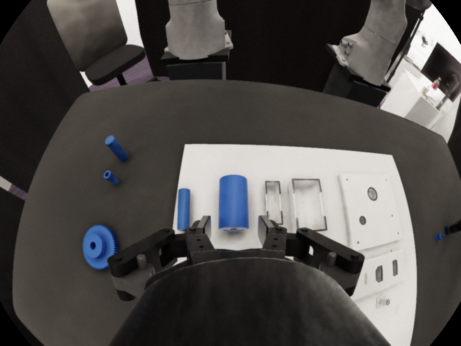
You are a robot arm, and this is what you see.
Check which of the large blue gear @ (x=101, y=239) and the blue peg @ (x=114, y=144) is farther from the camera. blue peg
